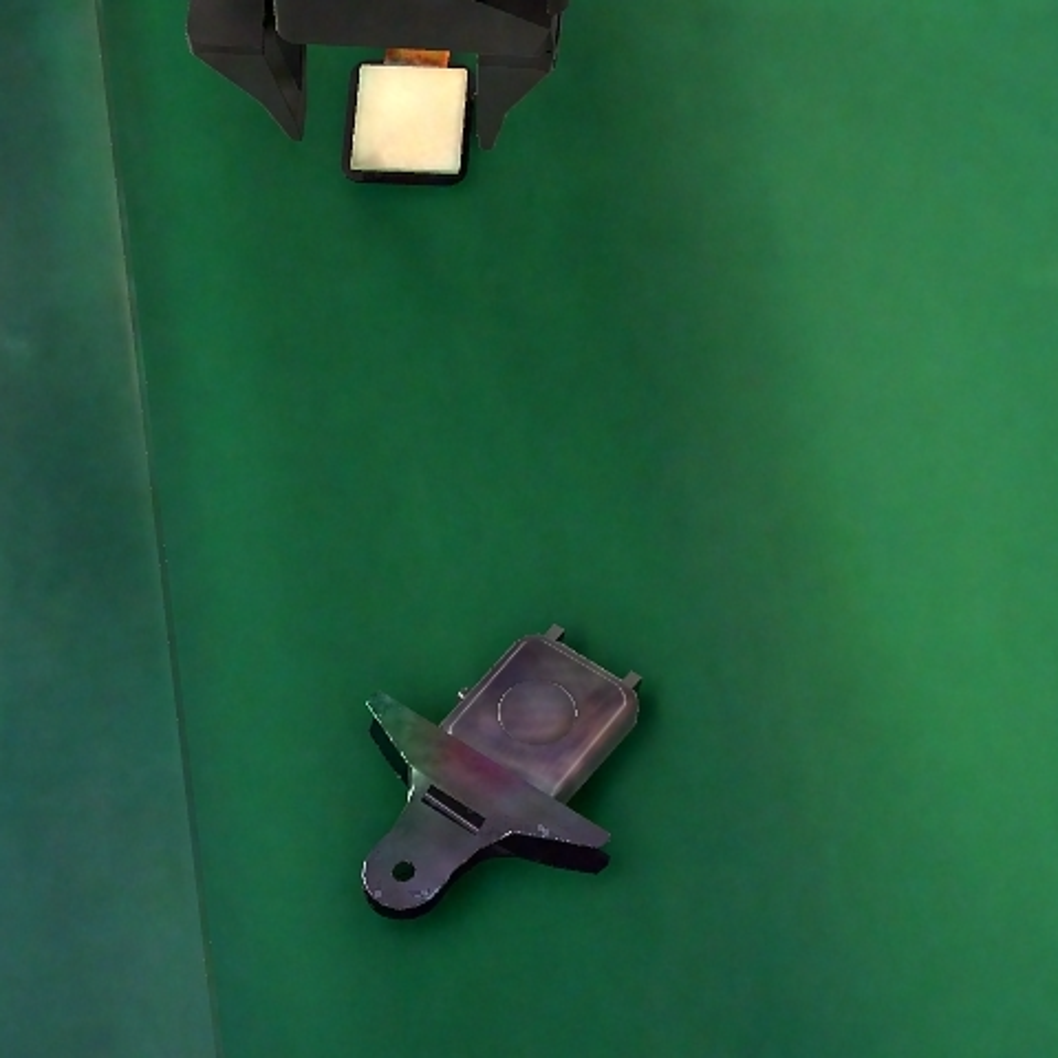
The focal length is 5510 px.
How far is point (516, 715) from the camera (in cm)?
138.2
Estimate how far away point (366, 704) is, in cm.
138.1
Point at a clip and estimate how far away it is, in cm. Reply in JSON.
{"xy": [505, 812], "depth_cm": 136.3}
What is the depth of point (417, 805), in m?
1.368
